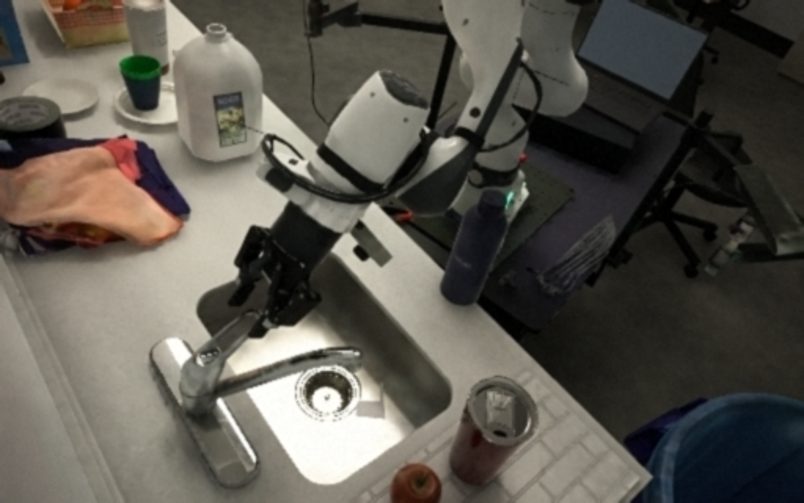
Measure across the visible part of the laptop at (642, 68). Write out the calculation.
Physical size ~ 33.7 cm
Edges: (582, 39), (679, 87)
Size in pixels = sqrt((679 - 582)**2 + (87 - 39)**2) = 108 px
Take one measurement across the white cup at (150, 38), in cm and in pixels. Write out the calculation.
Physical size ~ 7.8 cm
Edges: (130, 40), (167, 38)
Size in pixels = sqrt((167 - 130)**2 + (40 - 38)**2) = 37 px
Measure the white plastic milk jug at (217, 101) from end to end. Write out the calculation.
Physical size ~ 25.8 cm
Edges: (217, 23), (217, 161)
Size in pixels = 161 - 23 = 138 px
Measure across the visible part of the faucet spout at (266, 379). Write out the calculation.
Physical size ~ 24.0 cm
Edges: (182, 400), (362, 356)
Size in pixels = sqrt((362 - 182)**2 + (400 - 356)**2) = 185 px
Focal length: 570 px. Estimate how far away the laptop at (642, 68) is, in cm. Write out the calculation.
Depth = focal length * physical size / size in pixels = 570 * 33.7 / 108 = 177.9 cm
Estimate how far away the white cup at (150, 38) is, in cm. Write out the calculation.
Depth = focal length * physical size / size in pixels = 570 * 7.8 / 37 = 120.2 cm
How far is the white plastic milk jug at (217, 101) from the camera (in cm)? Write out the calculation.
Depth = focal length * physical size / size in pixels = 570 * 25.8 / 138 = 106.6 cm
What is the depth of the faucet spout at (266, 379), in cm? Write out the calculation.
Depth = focal length * physical size / size in pixels = 570 * 24.0 / 185 = 73.9 cm
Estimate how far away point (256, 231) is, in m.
0.71
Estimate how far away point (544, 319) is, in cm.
119.2
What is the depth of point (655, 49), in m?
1.73
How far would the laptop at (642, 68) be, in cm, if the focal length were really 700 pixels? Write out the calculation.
Depth = focal length * physical size / size in pixels = 700 * 33.7 / 108 = 218.4 cm
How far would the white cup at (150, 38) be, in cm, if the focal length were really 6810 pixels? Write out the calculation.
Depth = focal length * physical size / size in pixels = 6810 * 7.8 / 37 = 1435.6 cm
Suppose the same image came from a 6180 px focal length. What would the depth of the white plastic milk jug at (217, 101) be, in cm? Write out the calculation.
Depth = focal length * physical size / size in pixels = 6180 * 25.8 / 138 = 1155.4 cm
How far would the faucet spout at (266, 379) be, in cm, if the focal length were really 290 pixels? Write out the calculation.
Depth = focal length * physical size / size in pixels = 290 * 24.0 / 185 = 37.6 cm
